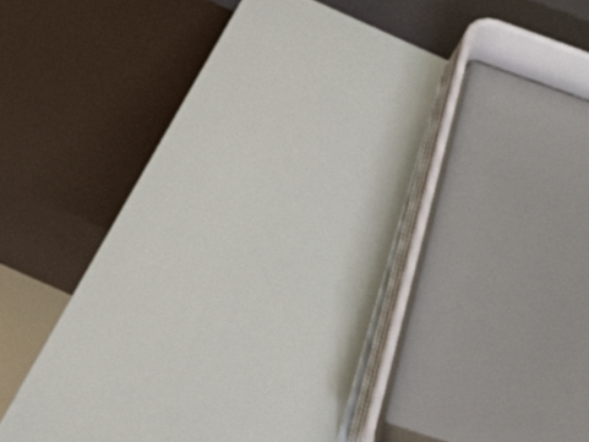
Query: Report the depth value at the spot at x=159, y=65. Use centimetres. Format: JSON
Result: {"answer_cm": 70.1}
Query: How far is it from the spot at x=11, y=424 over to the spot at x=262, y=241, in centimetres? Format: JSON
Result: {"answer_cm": 13.9}
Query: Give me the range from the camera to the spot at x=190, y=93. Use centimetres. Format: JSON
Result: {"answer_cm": 49.3}
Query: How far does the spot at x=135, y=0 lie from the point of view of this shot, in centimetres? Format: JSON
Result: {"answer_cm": 64.1}
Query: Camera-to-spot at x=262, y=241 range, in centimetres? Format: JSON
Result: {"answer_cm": 46.7}
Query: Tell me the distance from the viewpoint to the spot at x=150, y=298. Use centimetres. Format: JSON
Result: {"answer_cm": 44.8}
